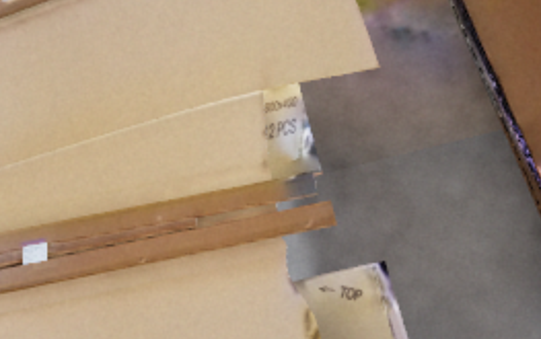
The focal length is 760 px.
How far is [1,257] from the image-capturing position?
69.56 inches

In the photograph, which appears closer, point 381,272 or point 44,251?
point 381,272

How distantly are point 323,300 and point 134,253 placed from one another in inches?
17.39

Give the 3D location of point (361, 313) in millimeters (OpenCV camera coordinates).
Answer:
(180, 290, 1578)

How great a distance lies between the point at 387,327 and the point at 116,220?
25.38 inches

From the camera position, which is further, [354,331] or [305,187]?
[305,187]

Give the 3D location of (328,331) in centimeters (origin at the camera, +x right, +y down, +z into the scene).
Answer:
(11.4, 32.7, 157.2)

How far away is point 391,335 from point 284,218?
336 mm

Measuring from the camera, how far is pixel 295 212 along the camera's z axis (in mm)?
1704

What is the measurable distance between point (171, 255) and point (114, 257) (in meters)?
0.14

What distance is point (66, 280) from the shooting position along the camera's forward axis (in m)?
1.74

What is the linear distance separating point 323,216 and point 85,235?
549 mm

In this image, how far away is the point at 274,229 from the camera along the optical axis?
5.563ft

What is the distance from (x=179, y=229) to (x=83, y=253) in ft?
0.77

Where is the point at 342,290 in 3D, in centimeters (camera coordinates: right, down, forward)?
(14.6, 24.9, 160.3)

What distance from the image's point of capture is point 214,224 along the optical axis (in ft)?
5.65

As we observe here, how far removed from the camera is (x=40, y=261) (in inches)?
68.87

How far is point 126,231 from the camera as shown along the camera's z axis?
68.78 inches

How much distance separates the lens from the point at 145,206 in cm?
174.6

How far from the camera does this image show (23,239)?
1758mm
